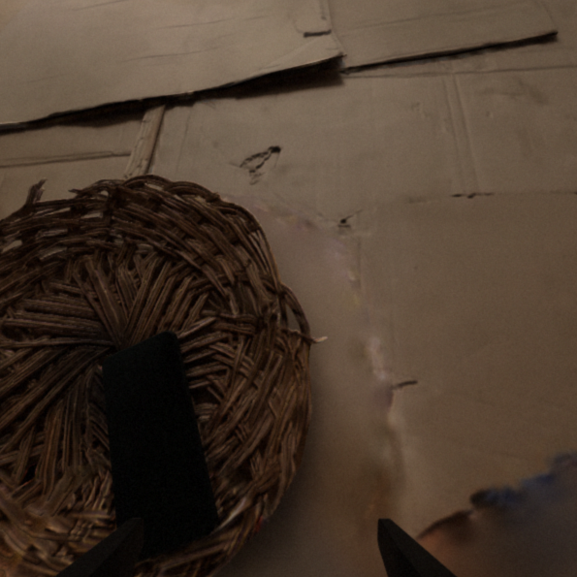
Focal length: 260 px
Q: camera to the black phone at column 176, row 514 distance pls
No need to be exact.
A: about 7 in
Q: Compute the norm of the vector from the black phone at column 176, row 514 to the surface at column 143, row 294. No need to be exact.
A: about 8 in
Q: what is distance between the surface at column 460, row 56 and the surface at column 166, row 40
No need to be exact.
A: about 18 in
Q: Guess how far the surface at column 143, row 294 is from the lens. No need to be exact.
A: about 11 in
Q: how far away is the surface at column 126, row 21 from the camera in this shot
No need to be exact.
A: about 20 in
Q: Compare the depth of the surface at column 469, row 3 and the surface at column 215, row 142. Which is farther?
A: the surface at column 469, row 3
Q: What is the direct line distance between the surface at column 126, row 21 and the surface at column 215, row 142? No need to be exact.
A: about 14 in
Q: Please report the distance between the lens and the surface at column 460, row 56. No need to be exact.
A: about 17 in
